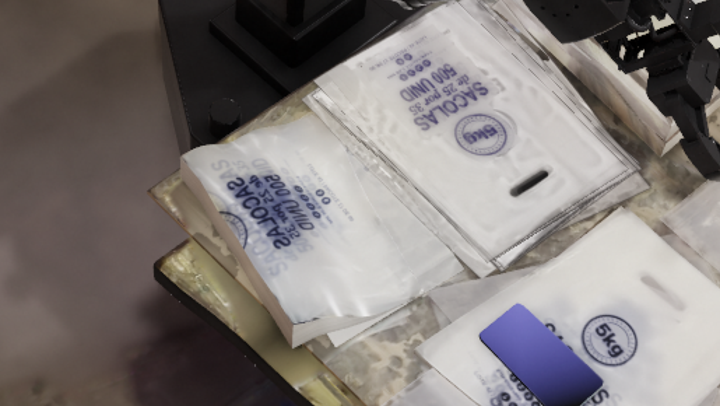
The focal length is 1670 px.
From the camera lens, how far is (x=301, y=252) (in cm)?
205.3

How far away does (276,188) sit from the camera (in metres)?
2.116

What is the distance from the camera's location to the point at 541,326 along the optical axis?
2.051 metres

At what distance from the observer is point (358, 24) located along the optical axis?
2878mm

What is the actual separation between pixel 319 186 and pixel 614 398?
18.39 inches

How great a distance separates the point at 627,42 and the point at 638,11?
9.6 cm

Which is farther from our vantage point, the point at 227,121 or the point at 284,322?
the point at 227,121

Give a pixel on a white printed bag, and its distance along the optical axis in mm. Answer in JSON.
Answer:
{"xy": [439, 136], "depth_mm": 2209}

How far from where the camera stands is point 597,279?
2.108 meters

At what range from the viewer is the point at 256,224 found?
206.0 centimetres

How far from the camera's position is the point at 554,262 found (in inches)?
83.37

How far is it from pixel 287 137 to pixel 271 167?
69 millimetres

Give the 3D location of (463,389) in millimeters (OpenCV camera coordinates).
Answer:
(124, 224, 2003)

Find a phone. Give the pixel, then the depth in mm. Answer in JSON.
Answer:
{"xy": [543, 356], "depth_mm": 2029}

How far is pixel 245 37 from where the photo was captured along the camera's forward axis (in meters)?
2.845

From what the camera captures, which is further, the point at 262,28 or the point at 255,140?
the point at 262,28

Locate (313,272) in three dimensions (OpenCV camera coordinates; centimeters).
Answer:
(-5.6, 8.4, 203.8)

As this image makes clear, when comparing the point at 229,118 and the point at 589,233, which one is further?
the point at 229,118

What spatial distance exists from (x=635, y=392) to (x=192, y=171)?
61.5cm
